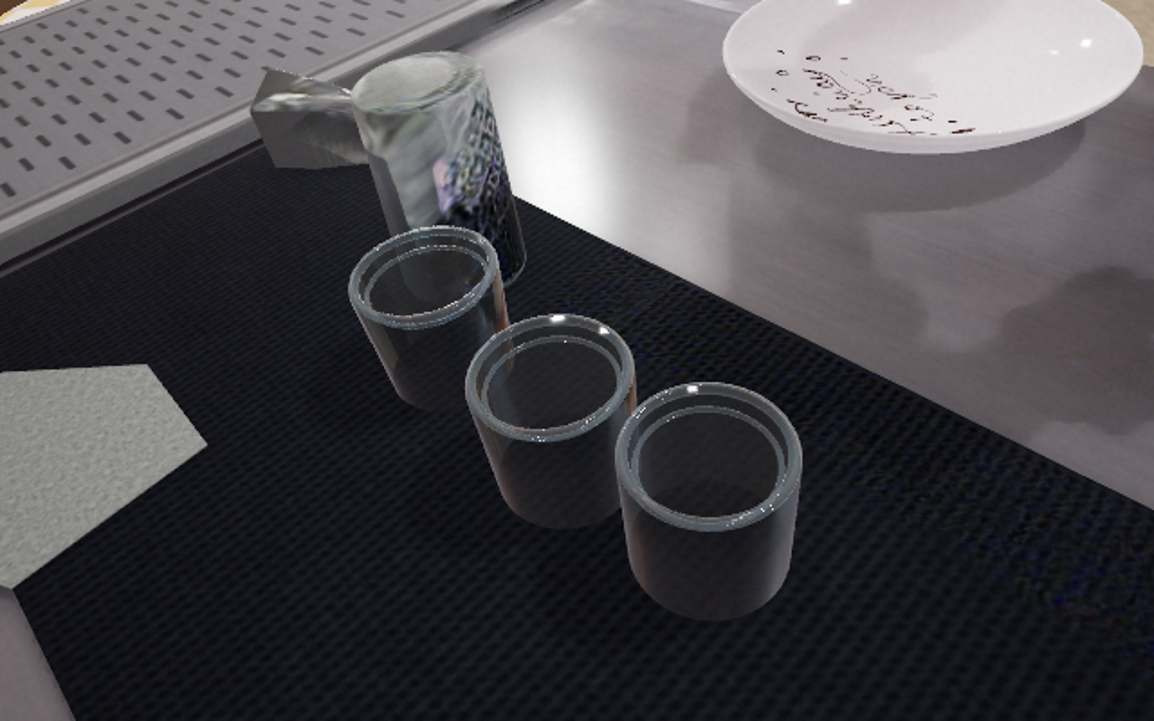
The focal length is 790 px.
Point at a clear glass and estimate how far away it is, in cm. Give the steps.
Position in the image: (431, 298)
Endpoints: (375, 350), (502, 284)
Apparent size = sqrt((502 - 375)^2 + (350 - 284)^2) = 143 px
Actual size: about 8.3 cm
Distance from the camera = focal length * actual size / apparent size = 790 * 8.3 / 143 = 45.9 cm
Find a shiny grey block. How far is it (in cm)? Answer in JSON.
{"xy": [307, 116], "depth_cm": 66.7}
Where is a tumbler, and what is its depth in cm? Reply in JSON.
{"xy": [561, 402], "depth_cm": 36.6}
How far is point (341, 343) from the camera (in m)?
0.537
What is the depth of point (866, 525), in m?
0.389
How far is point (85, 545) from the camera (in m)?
0.442
